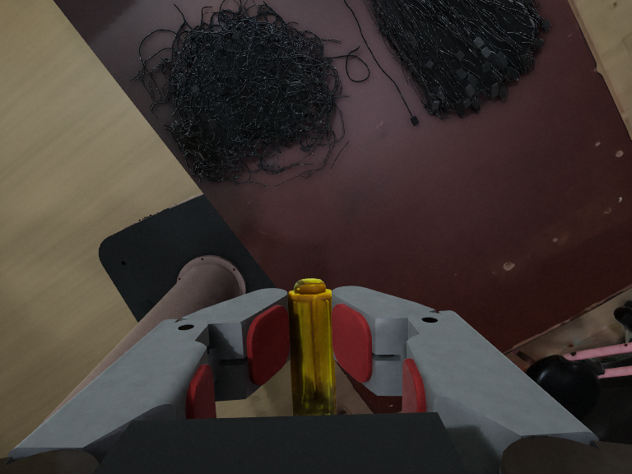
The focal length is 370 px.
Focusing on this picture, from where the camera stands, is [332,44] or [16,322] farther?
[16,322]

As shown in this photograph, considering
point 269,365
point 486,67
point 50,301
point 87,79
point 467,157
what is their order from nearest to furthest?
point 269,365
point 486,67
point 467,157
point 87,79
point 50,301

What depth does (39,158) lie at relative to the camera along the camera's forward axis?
3.938 ft

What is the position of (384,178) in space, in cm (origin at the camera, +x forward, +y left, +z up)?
(43.7, -8.1, 6.9)

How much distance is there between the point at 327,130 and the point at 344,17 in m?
0.116

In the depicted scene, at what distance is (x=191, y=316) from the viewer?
15.7 centimetres

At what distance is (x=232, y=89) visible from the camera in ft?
1.303

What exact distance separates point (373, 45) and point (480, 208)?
223 millimetres

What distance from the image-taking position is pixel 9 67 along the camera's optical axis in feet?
3.703

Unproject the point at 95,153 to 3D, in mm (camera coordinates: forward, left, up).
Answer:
(1194, 708, 269)

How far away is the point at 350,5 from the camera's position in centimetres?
39.0

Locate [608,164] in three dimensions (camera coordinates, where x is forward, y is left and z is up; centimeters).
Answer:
(43.0, -33.9, 8.4)

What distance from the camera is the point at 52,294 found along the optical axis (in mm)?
1327

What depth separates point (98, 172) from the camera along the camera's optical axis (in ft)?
3.971

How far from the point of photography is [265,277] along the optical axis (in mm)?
1027

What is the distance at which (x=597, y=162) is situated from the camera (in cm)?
43.0

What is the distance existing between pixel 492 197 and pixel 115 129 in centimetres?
115.5

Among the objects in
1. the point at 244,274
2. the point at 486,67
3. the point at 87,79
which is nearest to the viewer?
the point at 486,67

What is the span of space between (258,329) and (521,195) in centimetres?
40.0

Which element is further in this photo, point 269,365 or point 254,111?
point 254,111

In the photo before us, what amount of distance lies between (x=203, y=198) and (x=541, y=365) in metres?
0.982

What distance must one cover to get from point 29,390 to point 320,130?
5.466ft

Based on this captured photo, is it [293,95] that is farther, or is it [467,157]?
[467,157]
